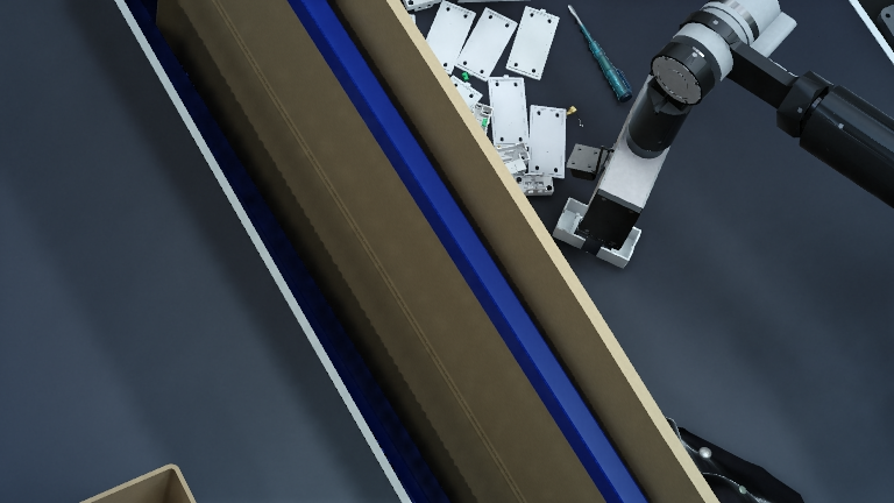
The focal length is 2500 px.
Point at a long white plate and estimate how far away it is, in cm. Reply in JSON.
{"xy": [534, 33], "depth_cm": 252.4}
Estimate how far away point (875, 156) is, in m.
2.070
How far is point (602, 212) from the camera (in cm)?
224.7
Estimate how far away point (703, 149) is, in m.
2.506
